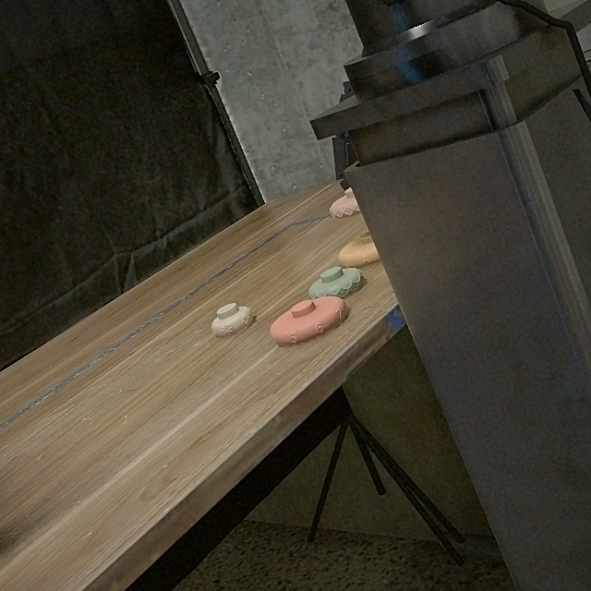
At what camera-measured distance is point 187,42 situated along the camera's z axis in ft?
5.822

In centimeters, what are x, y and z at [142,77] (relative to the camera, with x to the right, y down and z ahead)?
(-28.1, -40.2, 161.9)

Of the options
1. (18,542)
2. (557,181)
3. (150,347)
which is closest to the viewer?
(557,181)

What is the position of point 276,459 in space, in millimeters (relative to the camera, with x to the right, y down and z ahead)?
(-38, 330, 1770)

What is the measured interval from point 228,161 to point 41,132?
42.4cm

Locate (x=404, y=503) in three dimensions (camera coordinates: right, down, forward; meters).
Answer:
(0.249, 0.479, 2.021)

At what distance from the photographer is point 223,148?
1.751m

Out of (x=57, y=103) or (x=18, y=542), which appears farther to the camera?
(x=57, y=103)

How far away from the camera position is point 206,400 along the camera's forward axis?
2.818 feet

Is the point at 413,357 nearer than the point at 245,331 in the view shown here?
No

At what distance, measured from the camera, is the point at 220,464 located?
0.709m

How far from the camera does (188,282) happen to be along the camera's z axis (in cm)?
140.1

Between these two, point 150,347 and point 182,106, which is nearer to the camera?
point 150,347

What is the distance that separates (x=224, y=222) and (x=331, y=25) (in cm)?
42.8

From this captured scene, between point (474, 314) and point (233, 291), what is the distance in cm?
67.1

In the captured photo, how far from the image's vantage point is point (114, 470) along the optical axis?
788 mm

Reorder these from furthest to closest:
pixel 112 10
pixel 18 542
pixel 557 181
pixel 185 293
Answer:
pixel 112 10 → pixel 185 293 → pixel 18 542 → pixel 557 181

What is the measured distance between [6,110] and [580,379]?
111.9cm

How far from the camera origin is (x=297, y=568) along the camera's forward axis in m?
2.144

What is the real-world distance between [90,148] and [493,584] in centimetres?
116.8

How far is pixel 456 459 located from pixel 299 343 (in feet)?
3.437

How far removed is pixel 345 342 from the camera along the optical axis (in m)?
0.849

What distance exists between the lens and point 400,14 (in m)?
0.538
